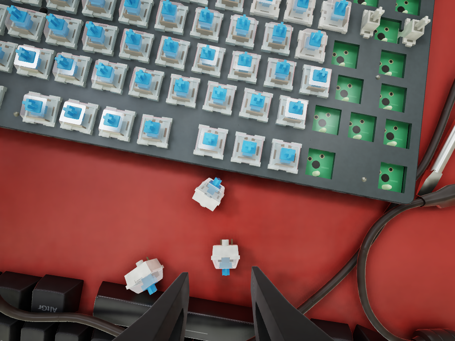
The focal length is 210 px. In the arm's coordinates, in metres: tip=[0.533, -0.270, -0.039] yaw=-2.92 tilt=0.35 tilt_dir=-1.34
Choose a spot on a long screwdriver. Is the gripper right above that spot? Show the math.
Long screwdriver: pixel (445, 150)
Spot straight below the gripper: (220, 266)
Gap right in the picture ≈ 0.132 m
Gap up in the picture ≈ 0.066 m
Picture right, in the arm's axes = (cos(yaw), sin(yaw)) = (cos(-2.92), sin(-2.92)) = (-0.976, -0.220)
Picture up, in the arm's axes = (-sin(yaw), cos(yaw)) = (0.220, -0.976)
Move = gap right × picture right + gap up × picture up = 0.132 × (-0.976, -0.220) + 0.066 × (0.220, -0.976) = (-0.114, -0.093) m
Target = tip + move = (0.533, -0.270) + (-0.114, -0.093) = (0.419, -0.363) m
Length of the move = √((-0.114)² + (-0.093)²) = 0.147 m
Lined up (within 0.02 m)? 0.147 ≥ 0.02, so no
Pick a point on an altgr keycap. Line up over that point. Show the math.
Altgr keycap: pixel (61, 297)
Spot straight below the gripper: (220, 266)
Gap right in the picture ≈ -0.085 m
Gap up in the picture ≈ -0.014 m
Picture right, in the arm's axes = (cos(yaw), sin(yaw)) = (cos(-2.92), sin(-2.92)) = (-0.976, -0.220)
Picture up, in the arm's axes = (-sin(yaw), cos(yaw)) = (0.220, -0.976)
Move = gap right × picture right + gap up × picture up = -0.085 × (-0.976, -0.220) + (-0.014) × (0.220, -0.976) = (0.080, 0.032) m
Target = tip + move = (0.533, -0.270) + (0.080, 0.032) = (0.613, -0.238) m
Length of the move = √(0.080² + 0.032²) = 0.086 m
Lined up before moving (within 0.02 m)? 0.086 ≥ 0.02, so no
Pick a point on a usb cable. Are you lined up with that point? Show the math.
Usb cable: pixel (444, 196)
Spot straight below the gripper: (220, 266)
Gap right in the picture ≈ 0.123 m
Gap up in the picture ≈ 0.040 m
Picture right, in the arm's axes = (cos(yaw), sin(yaw)) = (cos(-2.92), sin(-2.92)) = (-0.976, -0.220)
Picture up, in the arm's axes = (-sin(yaw), cos(yaw)) = (0.220, -0.976)
Move = gap right × picture right + gap up × picture up = 0.123 × (-0.976, -0.220) + 0.040 × (0.220, -0.976) = (-0.111, -0.066) m
Target = tip + move = (0.533, -0.270) + (-0.111, -0.066) = (0.422, -0.336) m
Length of the move = √((-0.111)² + (-0.066)²) = 0.129 m
Lined up (within 0.02 m)? 0.129 ≥ 0.02, so no
